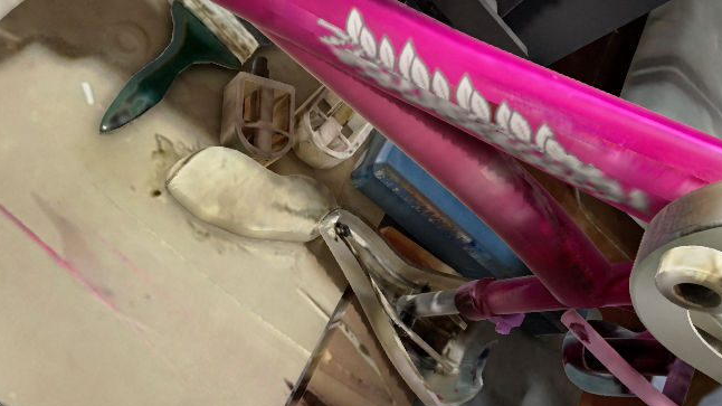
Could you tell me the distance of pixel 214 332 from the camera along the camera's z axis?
1.848 feet

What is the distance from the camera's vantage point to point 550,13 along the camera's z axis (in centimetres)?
94.5

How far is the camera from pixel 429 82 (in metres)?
0.317

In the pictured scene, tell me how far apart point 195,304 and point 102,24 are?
258 mm

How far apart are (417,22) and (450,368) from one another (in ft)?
1.256

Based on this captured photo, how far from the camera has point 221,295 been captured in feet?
1.887

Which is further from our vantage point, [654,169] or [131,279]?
[131,279]

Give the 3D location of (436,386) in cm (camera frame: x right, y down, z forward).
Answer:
(7.1, 17.2, 62.8)

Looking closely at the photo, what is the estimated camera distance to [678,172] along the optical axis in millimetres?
293

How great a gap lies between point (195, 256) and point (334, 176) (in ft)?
0.563

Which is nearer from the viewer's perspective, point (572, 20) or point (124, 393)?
point (124, 393)

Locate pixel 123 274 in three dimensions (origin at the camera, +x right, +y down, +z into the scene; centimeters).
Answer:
(-19.2, 5.8, 53.3)

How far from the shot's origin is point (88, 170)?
538 mm

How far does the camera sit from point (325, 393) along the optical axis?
59.6cm

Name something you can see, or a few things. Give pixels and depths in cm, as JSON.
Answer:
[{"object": "brownish-pink pedal", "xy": [265, 113], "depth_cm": 60.4}]

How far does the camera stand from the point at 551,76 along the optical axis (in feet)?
0.995

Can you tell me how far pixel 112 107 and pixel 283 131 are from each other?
15.0 centimetres
